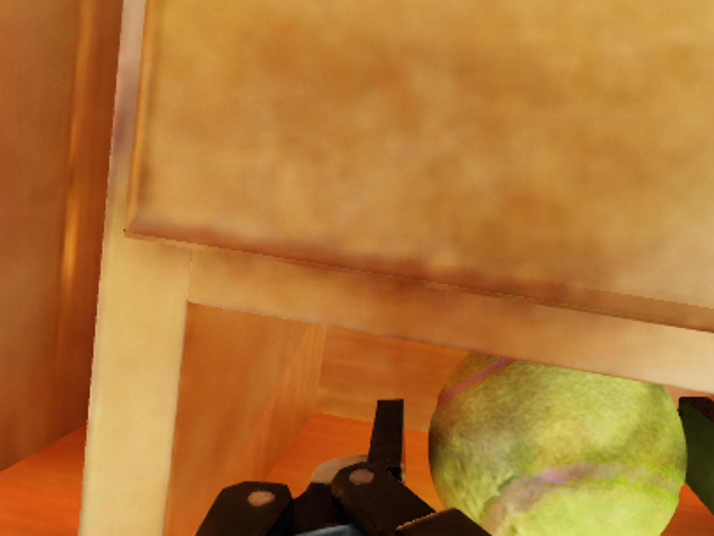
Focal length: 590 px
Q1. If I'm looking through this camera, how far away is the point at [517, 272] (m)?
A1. It's 0.085 m away.

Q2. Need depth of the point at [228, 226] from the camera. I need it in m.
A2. I'd estimate 0.091 m.

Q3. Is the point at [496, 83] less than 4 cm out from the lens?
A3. no

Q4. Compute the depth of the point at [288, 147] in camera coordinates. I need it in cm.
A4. I'd say 8.8 cm.

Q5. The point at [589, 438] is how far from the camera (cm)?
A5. Estimated at 11.8 cm.

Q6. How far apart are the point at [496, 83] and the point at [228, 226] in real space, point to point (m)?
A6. Estimated: 0.044 m.

